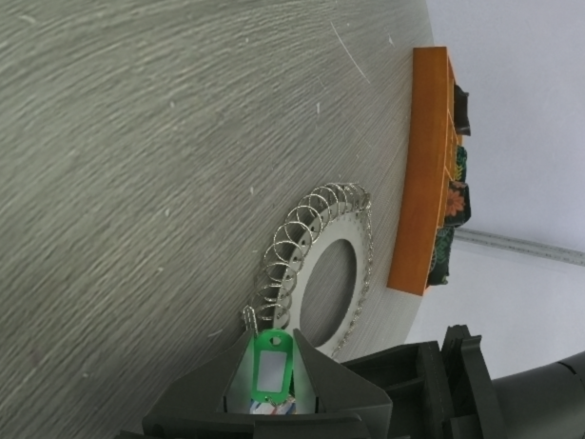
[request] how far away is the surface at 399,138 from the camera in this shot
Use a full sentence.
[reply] Looking through the camera, the surface at 399,138 is about 336 millimetres away.
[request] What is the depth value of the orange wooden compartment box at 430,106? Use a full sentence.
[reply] The orange wooden compartment box at 430,106 sits 350 millimetres from the camera.
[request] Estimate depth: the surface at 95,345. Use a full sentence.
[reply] Relative to the camera, the surface at 95,345 sits at a depth of 92 millimetres.
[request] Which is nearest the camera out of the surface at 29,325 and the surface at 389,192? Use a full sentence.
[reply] Of the surface at 29,325 and the surface at 389,192, the lower depth value goes to the surface at 29,325.
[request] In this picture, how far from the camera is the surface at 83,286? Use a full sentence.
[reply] The surface at 83,286 sits 87 millimetres from the camera.
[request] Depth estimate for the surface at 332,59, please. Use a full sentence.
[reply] From the lens, the surface at 332,59 is about 195 millimetres away.
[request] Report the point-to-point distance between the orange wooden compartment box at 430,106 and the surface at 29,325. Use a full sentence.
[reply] The surface at 29,325 lies at a distance from the orange wooden compartment box at 430,106 of about 434 millimetres.
